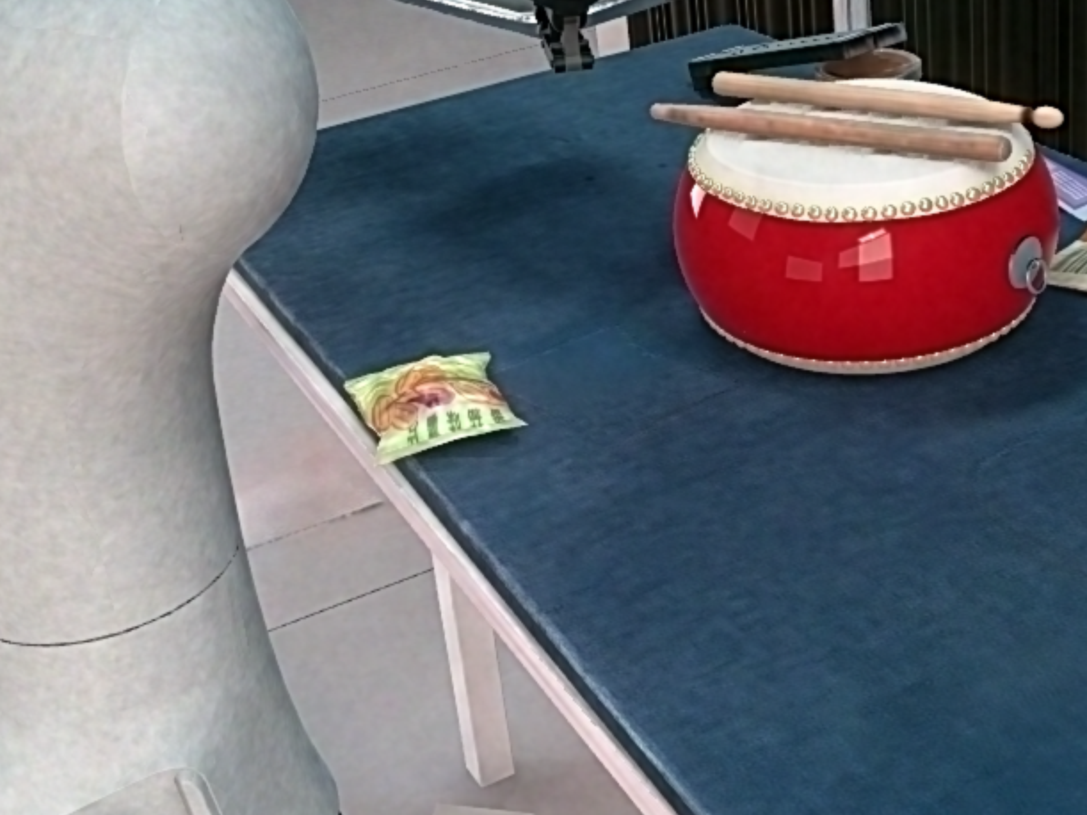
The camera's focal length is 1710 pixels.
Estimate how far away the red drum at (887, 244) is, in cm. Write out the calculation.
True size ≈ 22.6 cm
Edge pixels: (674, 225), (1053, 260)
Size in pixels = √((1053 − 674)² + (260 − 225)²) = 381 px
Distance = focal length × true size / size in pixels = 1710 × 22.6 / 381 = 101.4 cm
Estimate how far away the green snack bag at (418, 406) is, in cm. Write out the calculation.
True size ≈ 7.9 cm
Edge pixels: (366, 421), (494, 386)
Size in pixels = √((494 − 366)² + (421 − 386)²) = 133 px
Distance = focal length × true size / size in pixels = 1710 × 7.9 / 133 = 101.6 cm
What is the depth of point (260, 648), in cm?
67.6
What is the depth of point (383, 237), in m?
1.313
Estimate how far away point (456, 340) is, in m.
1.136
